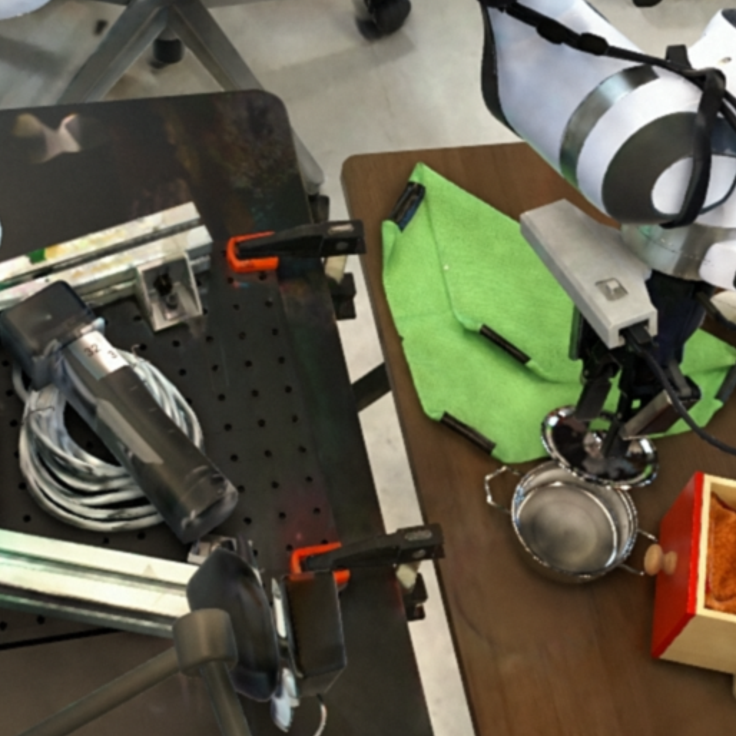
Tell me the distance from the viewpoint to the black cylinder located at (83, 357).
roughly 3.7 feet
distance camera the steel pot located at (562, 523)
roughly 4.2 feet
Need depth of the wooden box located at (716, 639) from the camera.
roughly 3.9 feet
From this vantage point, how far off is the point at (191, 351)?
roughly 4.0 feet
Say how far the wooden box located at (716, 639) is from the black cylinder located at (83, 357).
roughly 1.6 feet
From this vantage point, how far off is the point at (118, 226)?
roughly 4.0 feet
